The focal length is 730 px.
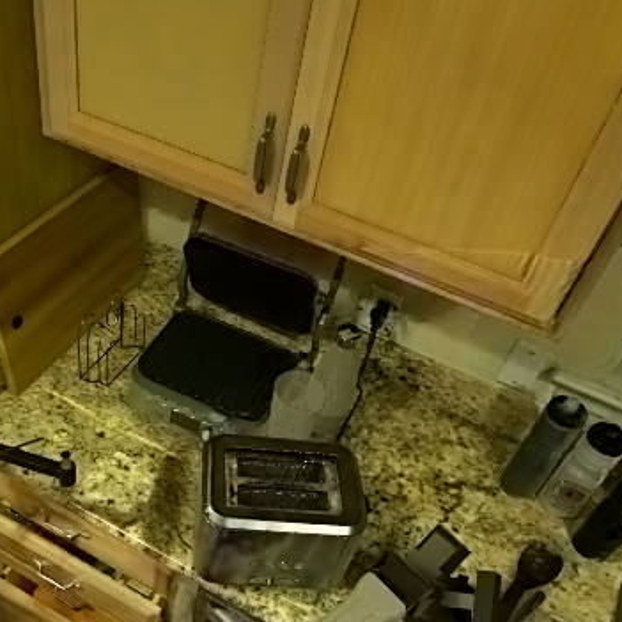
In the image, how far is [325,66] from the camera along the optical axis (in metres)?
0.989

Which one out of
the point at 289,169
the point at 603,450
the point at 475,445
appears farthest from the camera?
the point at 475,445

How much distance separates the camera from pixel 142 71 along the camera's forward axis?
1.111 m

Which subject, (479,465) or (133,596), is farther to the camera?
(479,465)

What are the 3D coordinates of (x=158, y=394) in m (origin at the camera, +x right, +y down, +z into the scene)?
(-0.298, 0.163, 1.394)

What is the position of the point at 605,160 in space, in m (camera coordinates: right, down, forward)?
(0.333, -0.169, 0.922)

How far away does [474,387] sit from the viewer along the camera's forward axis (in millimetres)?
1568

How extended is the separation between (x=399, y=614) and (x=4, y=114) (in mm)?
958

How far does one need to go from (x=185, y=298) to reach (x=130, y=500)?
1.638 ft

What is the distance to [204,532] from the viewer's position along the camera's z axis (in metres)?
1.104

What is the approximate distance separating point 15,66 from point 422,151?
653mm

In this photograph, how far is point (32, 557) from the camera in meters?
1.432

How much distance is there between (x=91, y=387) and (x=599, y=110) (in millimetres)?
1036

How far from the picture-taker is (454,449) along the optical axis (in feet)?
5.075

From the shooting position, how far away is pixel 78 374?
4.900ft

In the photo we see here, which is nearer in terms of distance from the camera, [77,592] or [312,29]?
[312,29]

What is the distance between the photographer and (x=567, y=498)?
4.647 ft
